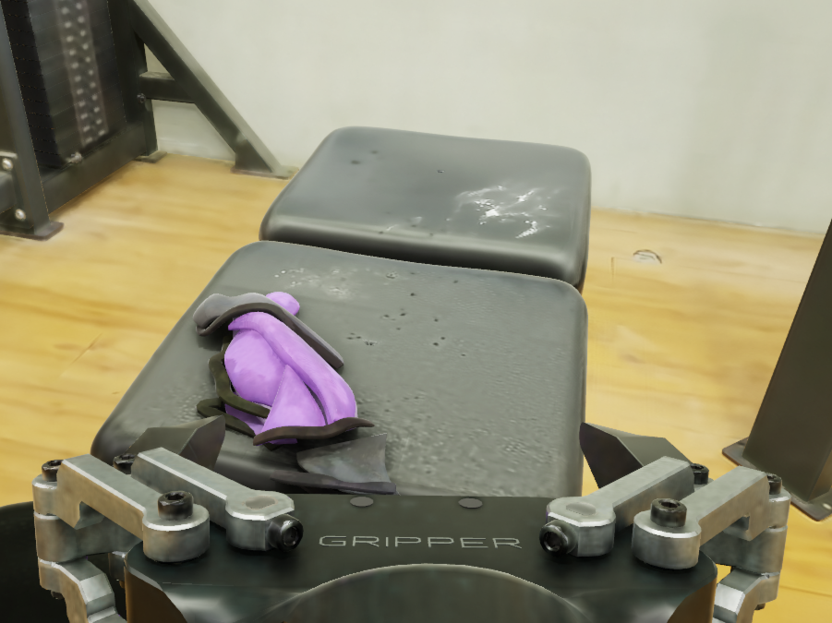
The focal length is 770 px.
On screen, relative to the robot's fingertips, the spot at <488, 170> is higher.
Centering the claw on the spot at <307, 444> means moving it 4 centimeters left and 5 centimeters down.
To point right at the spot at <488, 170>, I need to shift 8 centimeters right and 8 centimeters up.
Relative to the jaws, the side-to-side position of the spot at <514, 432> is 6 centimeters right.
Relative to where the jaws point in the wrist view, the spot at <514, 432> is 5 centimeters down.
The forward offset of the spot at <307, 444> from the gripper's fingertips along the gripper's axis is 12 centimeters.
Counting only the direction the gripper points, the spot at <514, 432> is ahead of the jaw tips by 13 centimeters.
